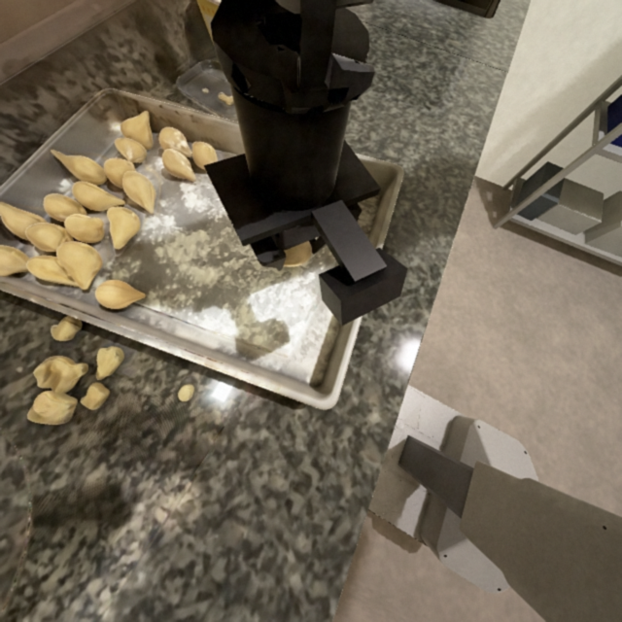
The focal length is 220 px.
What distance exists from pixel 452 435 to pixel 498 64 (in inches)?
43.94

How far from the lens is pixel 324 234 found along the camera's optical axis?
0.120 m

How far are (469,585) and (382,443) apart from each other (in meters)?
1.466

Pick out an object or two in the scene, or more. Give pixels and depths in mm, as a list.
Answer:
- yellow dough scrap [66, 331]: 218 mm
- teardrop dough pastry [111, 292]: 214 mm

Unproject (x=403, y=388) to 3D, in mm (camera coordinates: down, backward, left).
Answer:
(82, -231, -99)

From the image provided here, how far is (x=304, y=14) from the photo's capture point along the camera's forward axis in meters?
0.054

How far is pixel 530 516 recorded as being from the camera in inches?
15.88

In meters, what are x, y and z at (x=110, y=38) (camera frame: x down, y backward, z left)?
(-0.341, -0.272, 0.251)

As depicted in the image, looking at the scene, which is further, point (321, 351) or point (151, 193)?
point (151, 193)

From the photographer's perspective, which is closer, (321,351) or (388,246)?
(321,351)

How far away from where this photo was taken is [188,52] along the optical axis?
1.169 ft

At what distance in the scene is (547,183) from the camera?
48.29 inches

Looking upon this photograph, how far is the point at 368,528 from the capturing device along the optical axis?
3.304 ft

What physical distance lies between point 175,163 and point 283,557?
43.0 centimetres

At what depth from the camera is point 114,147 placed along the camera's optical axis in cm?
30.4

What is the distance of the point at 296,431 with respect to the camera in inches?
8.39

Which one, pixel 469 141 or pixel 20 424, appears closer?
pixel 20 424

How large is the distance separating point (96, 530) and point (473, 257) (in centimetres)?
191.8
